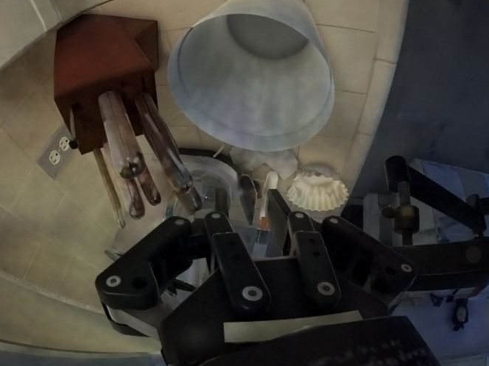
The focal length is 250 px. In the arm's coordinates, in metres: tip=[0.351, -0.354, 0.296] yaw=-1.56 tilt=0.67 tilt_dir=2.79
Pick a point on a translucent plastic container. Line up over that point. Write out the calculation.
Translucent plastic container: pixel (219, 83)
Where the gripper would land: (279, 39)
Error right in the image ≈ -0.060 m
Error up in the image ≈ -0.023 m
Image right, in the arm's axes = (cos(yaw), sin(yaw)) = (cos(-1.56), sin(-1.56)) = (0.011, -1.000)
Image up, in the arm's axes = (-sin(yaw), cos(yaw)) = (1.000, 0.011)
Move = error right × image right + error up × image up = -0.060 × (0.011, -1.000) + (-0.023) × (1.000, 0.011) = (-0.024, 0.060) m
New position = tip + move = (0.351, -0.354) + (-0.024, 0.060) = (0.327, -0.294) m
Length of the move = √((-0.024)² + 0.060²) = 0.065 m
Lined up before moving (within 0.02 m)? 0.065 ≥ 0.02, so no
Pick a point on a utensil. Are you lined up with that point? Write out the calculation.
Utensil: pixel (119, 212)
Where the gripper would land: (279, 39)
Error right in the image ≈ -0.127 m
Error up in the image ≈ -0.090 m
Image right, in the arm's axes = (cos(yaw), sin(yaw)) = (cos(-1.56), sin(-1.56)) = (0.011, -1.000)
Image up, in the arm's axes = (-sin(yaw), cos(yaw)) = (1.000, 0.011)
Move = error right × image right + error up × image up = -0.127 × (0.011, -1.000) + (-0.090) × (1.000, 0.011) = (-0.091, 0.126) m
New position = tip + move = (0.351, -0.354) + (-0.091, 0.126) = (0.260, -0.228) m
Length of the move = √((-0.091)² + 0.126²) = 0.155 m
Lined up (within 0.02 m)? 0.155 ≥ 0.02, so no
